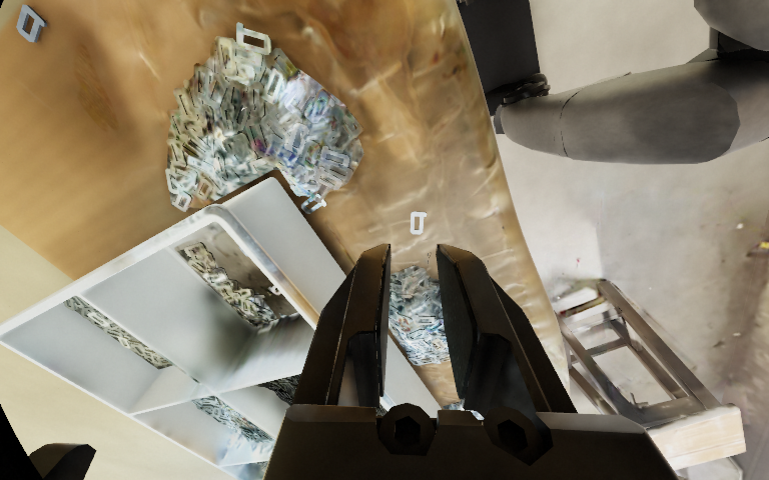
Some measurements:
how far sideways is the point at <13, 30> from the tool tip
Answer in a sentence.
Relative to the jaws, the side-to-side position of the point at <13, 30> is 14.9 centimeters to the left.
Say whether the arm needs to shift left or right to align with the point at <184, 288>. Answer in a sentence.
To grasp the point at <184, 288>, the jaws have to slide left.
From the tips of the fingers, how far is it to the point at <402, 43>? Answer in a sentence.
Distance from the claw tips to the point at <402, 43> is estimated at 7.2 centimeters.
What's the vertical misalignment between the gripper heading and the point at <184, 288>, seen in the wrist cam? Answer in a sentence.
In the gripper's own frame, the point at <184, 288>'s up/down displacement from the approach line is 3.9 centimeters down.
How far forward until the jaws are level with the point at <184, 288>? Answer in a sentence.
Projected onto the approach axis, the distance from the fingertips to the point at <184, 288> comes to 1.5 centimeters.
